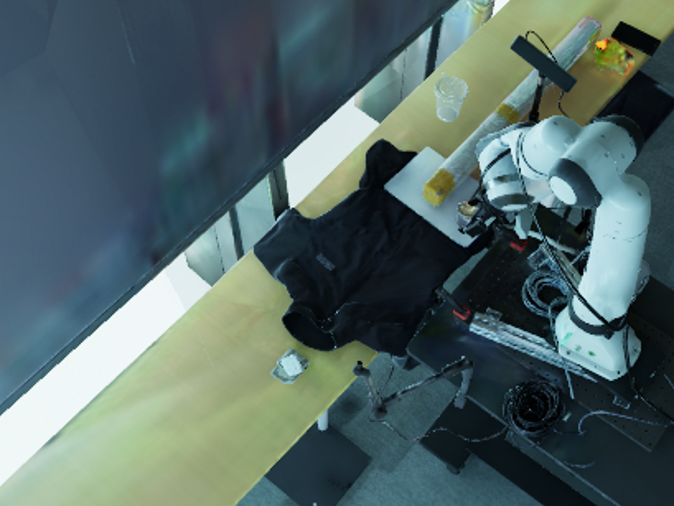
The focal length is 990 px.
Find the real distance, not the image one, between the coiled black cable @ (516, 389) and the coiled grey cable @ (551, 312). (Unit: meters) Answer: 0.23 m
For this image, determine the depth of the coiled grey cable @ (551, 312). (Unit: meters) Answer: 2.52 m
Which is closest to the camera between the black garment @ (348, 262) and the spot at (551, 155)? Answer: the spot at (551, 155)
I want to know how far the coiled black cable @ (516, 389) is from the camera. (Unit: meters) Answer: 2.43 m
The dark phone @ (643, 38) — depth (meters)? Answer: 3.08 m
Which one is deeper in the image, the spot at (646, 457) or the spot at (631, 112)? Answer: the spot at (631, 112)
At what distance from the camera does the spot at (523, 4) appear (meters)? Answer: 3.15 m
Where along the depth axis is the spot at (668, 134), counting from the camera (meters)? Answer: 3.77 m
